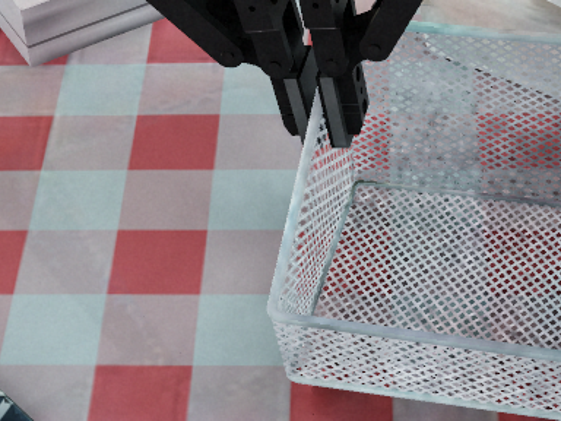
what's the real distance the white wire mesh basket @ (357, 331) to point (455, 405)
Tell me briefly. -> Estimated: 6.9 cm.
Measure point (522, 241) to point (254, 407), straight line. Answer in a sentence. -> It comes to 14.6 cm.
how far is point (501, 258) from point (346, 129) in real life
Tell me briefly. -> Around 8.7 cm, point to point.
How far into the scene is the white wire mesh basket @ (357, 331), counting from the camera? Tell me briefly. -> 59.6 cm or so.
